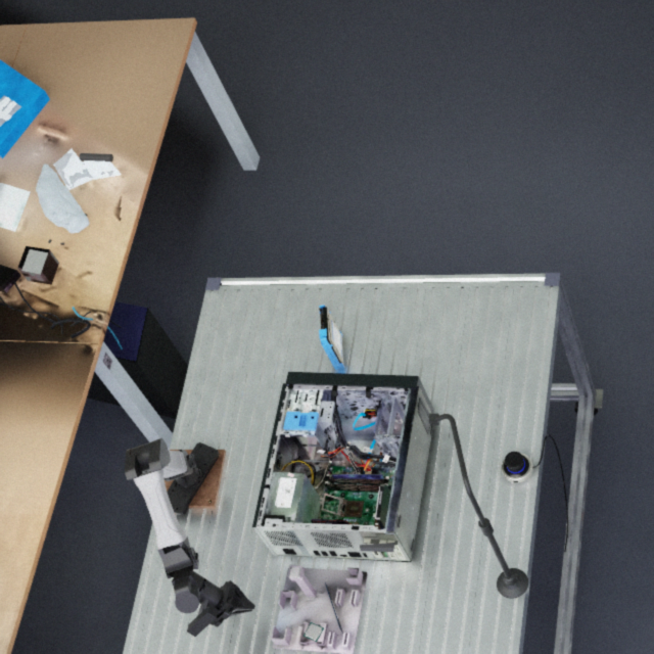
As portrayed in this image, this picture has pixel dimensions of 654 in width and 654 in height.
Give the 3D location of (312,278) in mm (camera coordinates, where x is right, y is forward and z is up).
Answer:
(-41, 4734, 134)

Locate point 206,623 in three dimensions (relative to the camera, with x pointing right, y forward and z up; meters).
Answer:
(-0.283, 4.025, -0.699)

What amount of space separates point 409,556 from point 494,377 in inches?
21.24

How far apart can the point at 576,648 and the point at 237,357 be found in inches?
48.99

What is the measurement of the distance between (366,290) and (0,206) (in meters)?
1.269

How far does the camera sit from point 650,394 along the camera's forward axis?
5105 millimetres

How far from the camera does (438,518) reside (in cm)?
424.1

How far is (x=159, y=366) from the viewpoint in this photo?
5.386 m

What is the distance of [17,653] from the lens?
524.4cm

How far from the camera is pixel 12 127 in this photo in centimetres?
532.1

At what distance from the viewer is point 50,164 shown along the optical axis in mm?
5264

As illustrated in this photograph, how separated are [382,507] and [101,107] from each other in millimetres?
1791

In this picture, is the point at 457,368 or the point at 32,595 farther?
the point at 32,595

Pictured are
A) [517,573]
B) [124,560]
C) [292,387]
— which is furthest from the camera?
[124,560]

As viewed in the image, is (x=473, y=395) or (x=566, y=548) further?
(x=566, y=548)

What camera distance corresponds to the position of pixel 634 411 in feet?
16.704

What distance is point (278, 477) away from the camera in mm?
4246
